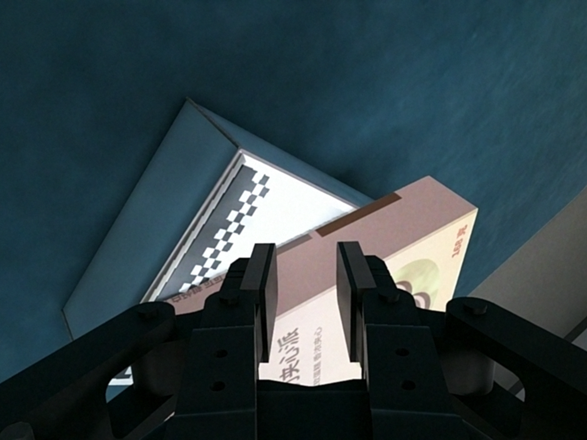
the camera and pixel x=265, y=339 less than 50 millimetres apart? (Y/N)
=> N
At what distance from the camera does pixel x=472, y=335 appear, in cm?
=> Approximately 10.0 centimetres.
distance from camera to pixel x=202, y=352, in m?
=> Maybe 0.084 metres.
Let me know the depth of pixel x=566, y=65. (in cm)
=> The camera is 37.4 centimetres from pixel x=566, y=65.
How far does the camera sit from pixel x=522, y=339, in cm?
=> That's 9.5 centimetres.
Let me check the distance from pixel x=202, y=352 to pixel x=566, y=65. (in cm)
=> Straight line: 39.6 centimetres.
